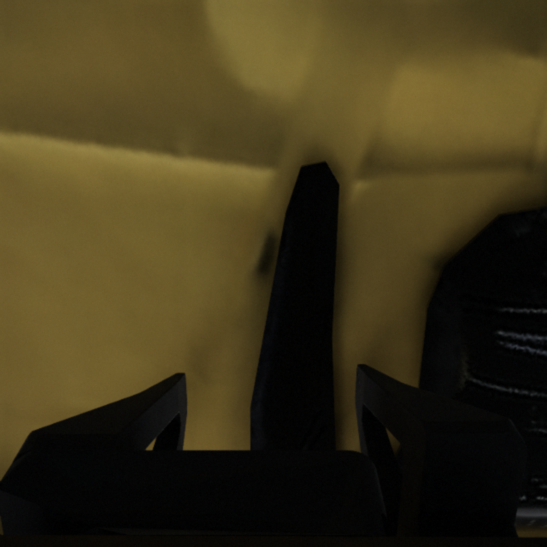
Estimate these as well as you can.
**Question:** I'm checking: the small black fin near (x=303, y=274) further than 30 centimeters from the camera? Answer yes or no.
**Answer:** no

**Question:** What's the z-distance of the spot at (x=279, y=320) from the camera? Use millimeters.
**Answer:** roughly 194 millimeters

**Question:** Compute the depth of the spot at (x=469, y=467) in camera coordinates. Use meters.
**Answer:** roughly 0.124 meters

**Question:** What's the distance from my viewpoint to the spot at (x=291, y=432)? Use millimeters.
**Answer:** roughly 208 millimeters

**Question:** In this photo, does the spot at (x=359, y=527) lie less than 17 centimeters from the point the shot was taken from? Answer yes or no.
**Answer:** yes

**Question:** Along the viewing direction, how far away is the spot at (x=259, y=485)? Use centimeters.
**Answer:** roughly 11.4 centimeters

